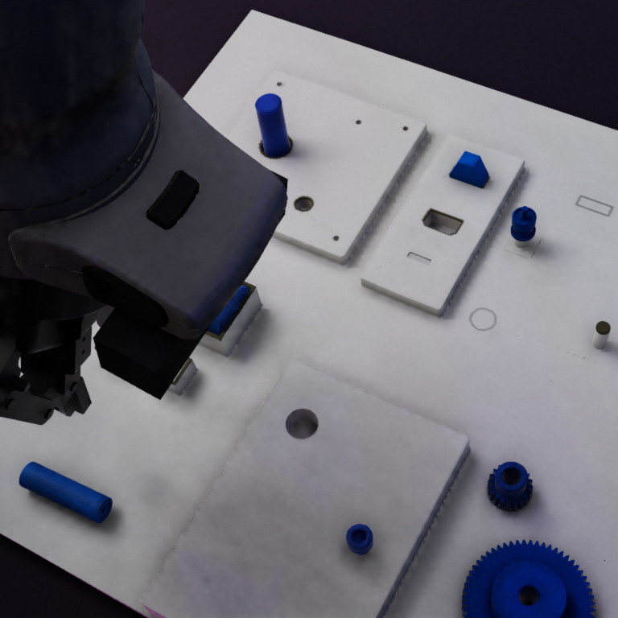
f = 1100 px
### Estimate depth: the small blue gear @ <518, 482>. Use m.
0.538 meters

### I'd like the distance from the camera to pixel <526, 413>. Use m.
0.579 meters

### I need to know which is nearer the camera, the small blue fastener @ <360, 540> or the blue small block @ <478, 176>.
The small blue fastener

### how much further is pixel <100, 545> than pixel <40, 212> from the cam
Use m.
0.223 meters

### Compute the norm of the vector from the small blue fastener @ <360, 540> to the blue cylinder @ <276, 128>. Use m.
0.256 meters

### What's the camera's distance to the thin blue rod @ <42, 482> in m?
0.571 meters

